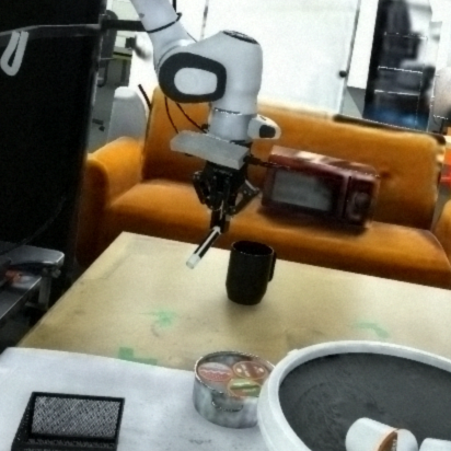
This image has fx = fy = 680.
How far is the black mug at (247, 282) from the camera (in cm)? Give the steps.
Actual span ≈ 12.6 cm
Edges: (244, 305), (255, 242)
Span in pixels = √((255 − 244)² + (305 − 242)²) = 64 px
Depth = focal length × actual span ÷ span in pixels = 680 × 12.6 ÷ 64 = 133.9 cm
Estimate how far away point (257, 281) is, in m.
1.278
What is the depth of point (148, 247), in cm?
150.5
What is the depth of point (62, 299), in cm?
118.7
